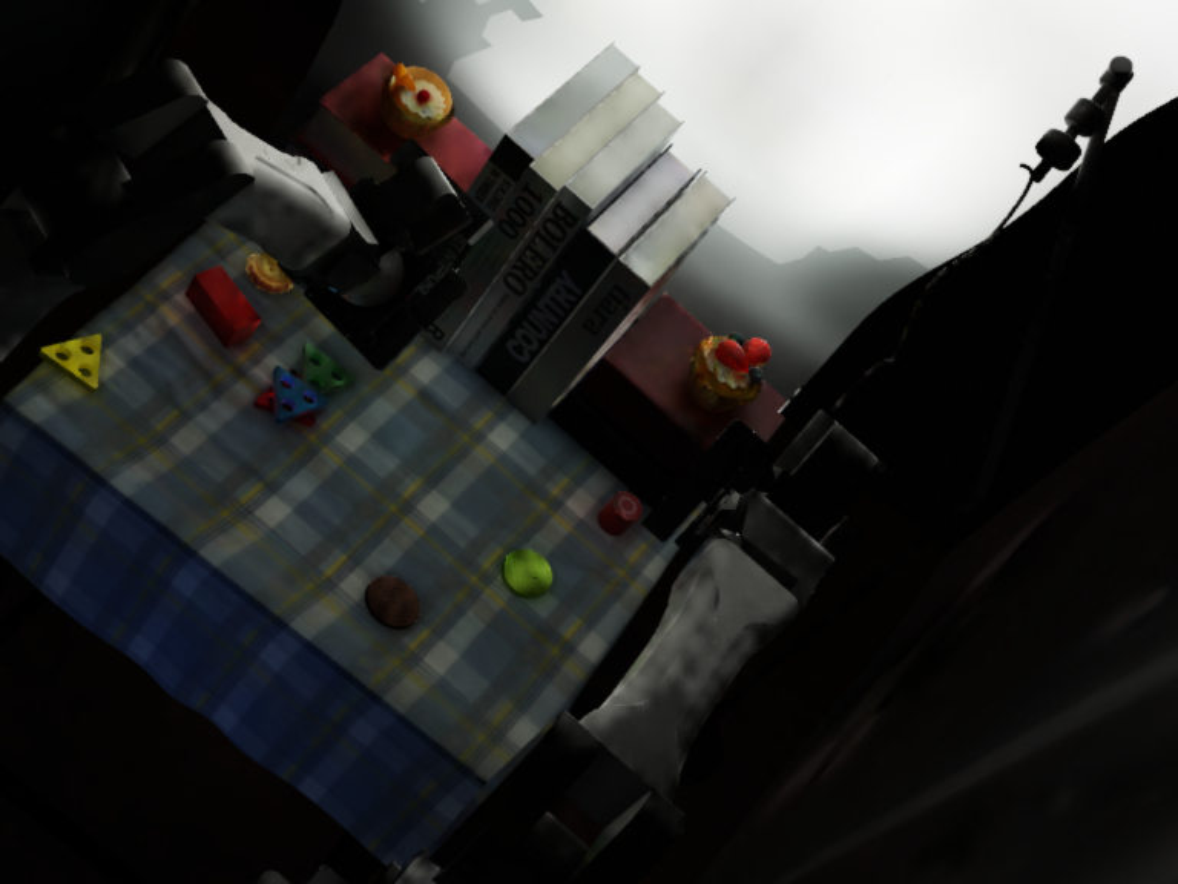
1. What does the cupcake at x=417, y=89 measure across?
In reality, the cupcake at x=417, y=89 is 0.07m wide.
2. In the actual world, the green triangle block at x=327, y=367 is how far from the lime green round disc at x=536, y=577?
Measured in 3D, the distance from the green triangle block at x=327, y=367 to the lime green round disc at x=536, y=577 is 0.25m.
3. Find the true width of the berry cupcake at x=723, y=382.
The span of the berry cupcake at x=723, y=382 from edge to edge is 0.06m.
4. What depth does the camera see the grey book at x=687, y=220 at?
The grey book at x=687, y=220 lies at roughly 1.70m from the camera.
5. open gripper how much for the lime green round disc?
The span of the lime green round disc from edge to edge is 0.04m.
